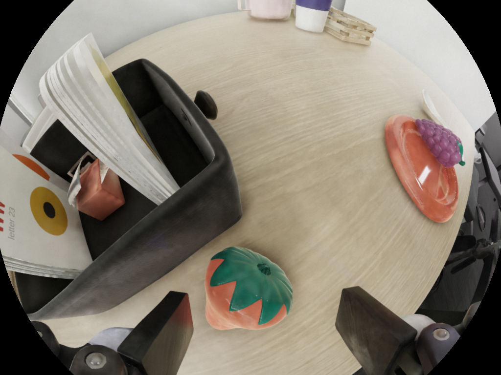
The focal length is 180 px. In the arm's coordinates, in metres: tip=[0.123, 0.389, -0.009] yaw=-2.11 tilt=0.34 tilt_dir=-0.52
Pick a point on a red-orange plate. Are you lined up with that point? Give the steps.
Red-orange plate: at (434, 196)
Spot straight below the gripper: (263, 296)
Offset right in the picture: about 0.186 m
Offset up in the picture: about 0.060 m
Picture right, in the arm's axes = (cos(yaw), sin(yaw)) = (cos(-2.11), sin(-2.11)) = (-0.513, -0.858)
Picture up, in the arm's axes = (-sin(yaw), cos(yaw)) = (0.858, -0.513)
Move = offset right * picture right + offset up * picture up = 0.186 * (-0.513, -0.858) + 0.060 * (0.858, -0.513) = (-0.044, -0.190) m
Target = tip + move = (0.123, 0.389) + (-0.044, -0.190) = (0.079, 0.199) m
Distance to move = sqrt((-0.044)^2 + (-0.190)^2) = 0.195 m
Lined up (within 0.02 m)? 0.195 >= 0.02, so no
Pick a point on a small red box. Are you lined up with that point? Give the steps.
Small red box: at (97, 197)
Spot straight below the gripper: (263, 296)
Offset right in the picture: about -0.105 m
Offset up in the picture: about 0.049 m
Picture right, in the arm's axes = (cos(yaw), sin(yaw)) = (cos(-2.11), sin(-2.11)) = (-0.513, -0.858)
Picture up, in the arm's axes = (-sin(yaw), cos(yaw)) = (0.858, -0.513)
Move = offset right * picture right + offset up * picture up = -0.105 * (-0.513, -0.858) + 0.049 * (0.858, -0.513) = (0.096, 0.065) m
Target = tip + move = (0.123, 0.389) + (0.096, 0.065) = (0.219, 0.454) m
Distance to move = sqrt(0.096^2 + 0.065^2) = 0.116 m
Lined up (within 0.02 m)? 0.116 >= 0.02, so no
